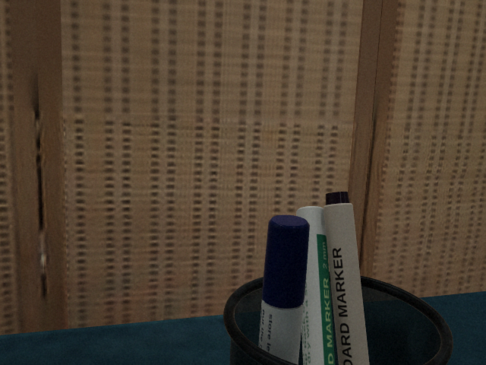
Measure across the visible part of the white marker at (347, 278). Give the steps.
Actual size ≈ 1.4 cm
Opposite edges: (330, 280), (360, 277)
Size in the image = √((360 - 330)² + (280 - 277)²) = 30 px
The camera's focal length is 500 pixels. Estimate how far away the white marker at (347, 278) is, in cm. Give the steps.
Distance = focal length · actual size / size in the image = 500 · 1.4 / 30 = 23.3 cm
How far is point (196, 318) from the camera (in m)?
0.390
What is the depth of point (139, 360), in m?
0.331
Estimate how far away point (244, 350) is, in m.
0.177
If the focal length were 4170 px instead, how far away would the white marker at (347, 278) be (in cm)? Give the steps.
Distance = focal length · actual size / size in the image = 4170 · 1.4 / 30 = 194.6 cm
